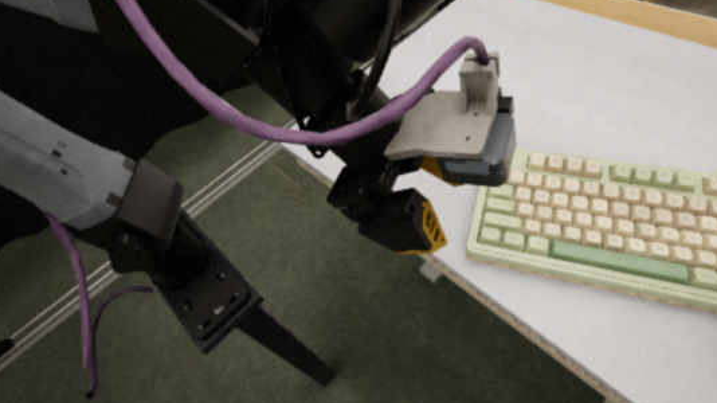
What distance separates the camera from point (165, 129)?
1328 millimetres

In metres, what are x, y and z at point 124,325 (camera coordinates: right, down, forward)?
(-0.690, 0.366, 1.212)

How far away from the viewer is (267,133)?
0.152 metres

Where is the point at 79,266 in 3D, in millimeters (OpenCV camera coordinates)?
(-240, 56, 354)

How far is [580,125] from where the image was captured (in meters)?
0.494

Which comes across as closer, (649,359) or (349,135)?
(349,135)

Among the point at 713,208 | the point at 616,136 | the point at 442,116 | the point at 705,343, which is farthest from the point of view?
the point at 616,136

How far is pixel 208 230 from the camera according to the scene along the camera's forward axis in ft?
4.433

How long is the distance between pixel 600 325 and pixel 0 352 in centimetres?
155.5

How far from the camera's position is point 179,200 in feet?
1.337

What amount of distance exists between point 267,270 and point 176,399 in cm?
39.3

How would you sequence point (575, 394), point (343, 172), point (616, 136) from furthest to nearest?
point (575, 394), point (616, 136), point (343, 172)

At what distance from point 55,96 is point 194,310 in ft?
3.016

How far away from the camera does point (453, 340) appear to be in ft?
3.238

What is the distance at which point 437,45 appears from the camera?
0.648 meters

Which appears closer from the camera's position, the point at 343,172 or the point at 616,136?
the point at 343,172

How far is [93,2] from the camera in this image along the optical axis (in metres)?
0.190

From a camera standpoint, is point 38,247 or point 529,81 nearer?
point 529,81

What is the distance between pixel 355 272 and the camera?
1.151 metres

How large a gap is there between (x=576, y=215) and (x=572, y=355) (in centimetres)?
13.6

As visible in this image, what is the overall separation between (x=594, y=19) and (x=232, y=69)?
63.8 centimetres

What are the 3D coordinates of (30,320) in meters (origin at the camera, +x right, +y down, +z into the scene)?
(-1.003, 0.363, 1.271)

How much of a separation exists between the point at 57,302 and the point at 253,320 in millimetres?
1041
